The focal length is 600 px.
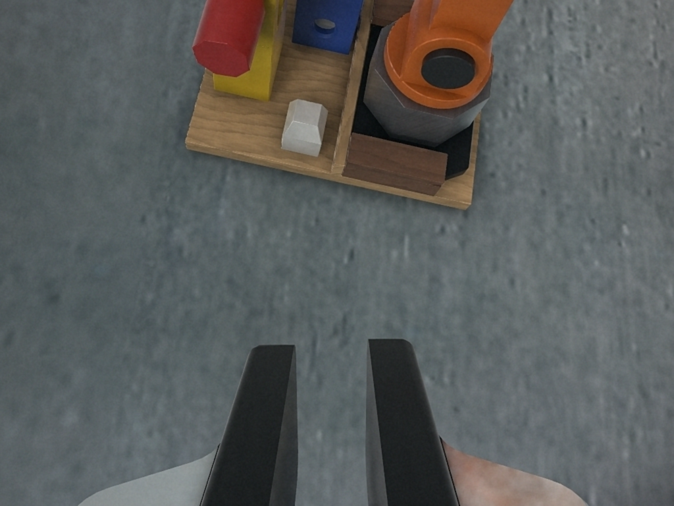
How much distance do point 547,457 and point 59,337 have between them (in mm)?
164

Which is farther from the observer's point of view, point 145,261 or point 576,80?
point 576,80

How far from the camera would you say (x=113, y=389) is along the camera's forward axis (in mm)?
187

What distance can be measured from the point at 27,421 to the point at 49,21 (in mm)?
142

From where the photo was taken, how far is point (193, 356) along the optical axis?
0.634ft

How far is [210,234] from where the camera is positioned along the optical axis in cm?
20.6

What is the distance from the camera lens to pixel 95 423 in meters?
0.183

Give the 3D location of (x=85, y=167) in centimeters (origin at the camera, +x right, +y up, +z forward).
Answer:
(-8.7, 2.9, 20.6)

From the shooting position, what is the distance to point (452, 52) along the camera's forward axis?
17.2cm

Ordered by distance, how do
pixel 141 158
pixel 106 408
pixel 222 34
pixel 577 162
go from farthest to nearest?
1. pixel 577 162
2. pixel 141 158
3. pixel 106 408
4. pixel 222 34

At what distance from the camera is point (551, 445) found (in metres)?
0.202

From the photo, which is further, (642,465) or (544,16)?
(544,16)

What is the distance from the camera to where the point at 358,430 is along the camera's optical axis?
194 millimetres

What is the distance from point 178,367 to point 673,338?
177 mm

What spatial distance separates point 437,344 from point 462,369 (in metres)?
0.012

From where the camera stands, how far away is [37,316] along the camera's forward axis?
0.623 ft

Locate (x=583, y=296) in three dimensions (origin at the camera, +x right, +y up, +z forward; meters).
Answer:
(0.090, -0.016, 0.220)
